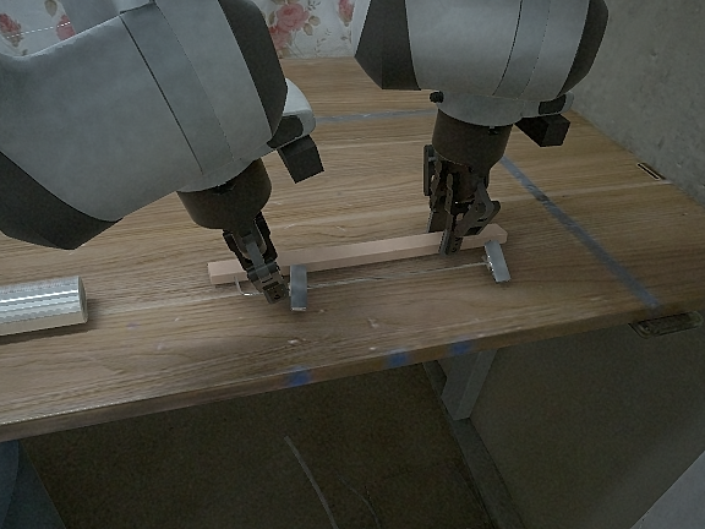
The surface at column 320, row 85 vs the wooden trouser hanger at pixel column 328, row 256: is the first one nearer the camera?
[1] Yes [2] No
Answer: 2
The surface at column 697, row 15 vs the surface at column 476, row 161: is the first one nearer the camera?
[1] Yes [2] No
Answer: 2
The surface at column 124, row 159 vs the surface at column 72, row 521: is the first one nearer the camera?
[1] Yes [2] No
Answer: 1
